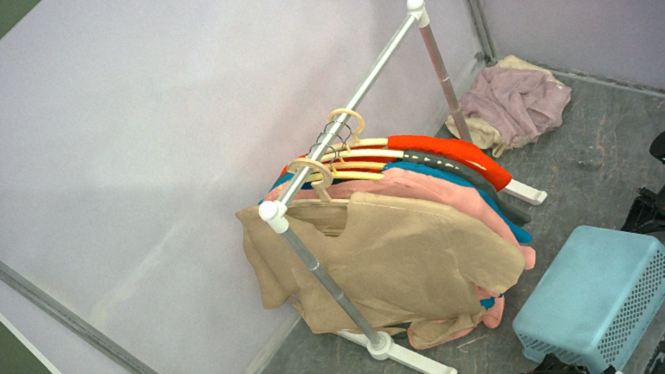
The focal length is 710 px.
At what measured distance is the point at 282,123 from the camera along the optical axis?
5.030 feet

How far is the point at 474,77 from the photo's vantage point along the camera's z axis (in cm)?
204.9

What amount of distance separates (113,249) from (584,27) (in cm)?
123.6

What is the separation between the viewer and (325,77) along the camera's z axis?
1590mm

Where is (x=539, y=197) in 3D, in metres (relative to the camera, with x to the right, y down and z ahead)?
(0.470, 0.025, 1.611)

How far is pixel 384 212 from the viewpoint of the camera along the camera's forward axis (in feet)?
4.038

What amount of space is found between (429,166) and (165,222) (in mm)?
518

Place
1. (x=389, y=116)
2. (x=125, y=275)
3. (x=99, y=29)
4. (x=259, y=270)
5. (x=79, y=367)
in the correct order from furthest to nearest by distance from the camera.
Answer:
(x=389, y=116), (x=259, y=270), (x=125, y=275), (x=99, y=29), (x=79, y=367)

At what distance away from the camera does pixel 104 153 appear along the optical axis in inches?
48.45

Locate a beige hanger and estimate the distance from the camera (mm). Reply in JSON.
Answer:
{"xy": [322, 192], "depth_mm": 1253}

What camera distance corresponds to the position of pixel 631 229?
1.397 metres

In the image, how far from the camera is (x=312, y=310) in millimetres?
1529

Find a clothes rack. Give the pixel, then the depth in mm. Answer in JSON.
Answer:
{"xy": [377, 345], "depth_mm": 1532}

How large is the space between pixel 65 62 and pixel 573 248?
3.311 ft

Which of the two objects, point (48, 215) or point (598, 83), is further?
point (598, 83)

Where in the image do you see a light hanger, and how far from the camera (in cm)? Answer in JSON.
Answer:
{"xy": [373, 140], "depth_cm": 128.2}

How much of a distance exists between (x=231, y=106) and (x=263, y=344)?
0.610 m

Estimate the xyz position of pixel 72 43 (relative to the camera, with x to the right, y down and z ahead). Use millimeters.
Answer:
(-414, -228, 1129)

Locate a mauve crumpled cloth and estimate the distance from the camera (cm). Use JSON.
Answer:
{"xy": [528, 104], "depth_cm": 174.4}

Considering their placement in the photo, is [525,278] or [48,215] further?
[525,278]

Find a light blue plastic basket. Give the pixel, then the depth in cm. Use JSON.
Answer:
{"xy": [592, 284], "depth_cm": 133.1}

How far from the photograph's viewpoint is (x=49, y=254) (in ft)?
3.967
